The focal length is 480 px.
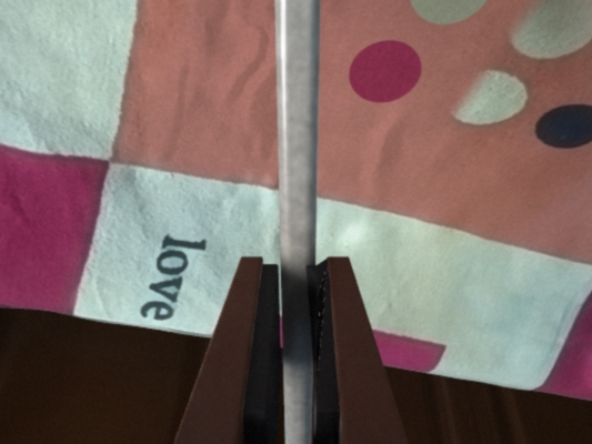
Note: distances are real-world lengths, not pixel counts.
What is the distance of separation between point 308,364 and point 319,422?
4.1 centimetres

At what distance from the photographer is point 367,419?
5.8 cm

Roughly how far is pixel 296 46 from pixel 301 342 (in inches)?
2.27

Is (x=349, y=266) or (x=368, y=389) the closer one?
(x=368, y=389)

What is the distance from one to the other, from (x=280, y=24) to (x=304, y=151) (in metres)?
0.020

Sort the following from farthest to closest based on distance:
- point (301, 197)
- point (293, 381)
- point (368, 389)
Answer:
point (293, 381)
point (301, 197)
point (368, 389)

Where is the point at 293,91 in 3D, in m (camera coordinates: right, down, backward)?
(0.000, -0.020, -0.075)

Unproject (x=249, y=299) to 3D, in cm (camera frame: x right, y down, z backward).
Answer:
(-0.8, 1.3, -7.9)

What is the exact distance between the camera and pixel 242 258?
91 millimetres

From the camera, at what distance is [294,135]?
7.8 centimetres

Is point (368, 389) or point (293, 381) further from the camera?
point (293, 381)

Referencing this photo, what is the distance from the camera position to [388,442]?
0.055m

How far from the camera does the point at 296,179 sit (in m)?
0.081

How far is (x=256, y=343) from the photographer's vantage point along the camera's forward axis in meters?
0.071

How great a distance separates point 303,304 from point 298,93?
41 millimetres

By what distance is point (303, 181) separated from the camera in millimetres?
82

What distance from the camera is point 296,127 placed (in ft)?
0.253

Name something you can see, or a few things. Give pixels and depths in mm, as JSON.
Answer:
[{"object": "chopstick", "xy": [290, 71], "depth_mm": 73}]
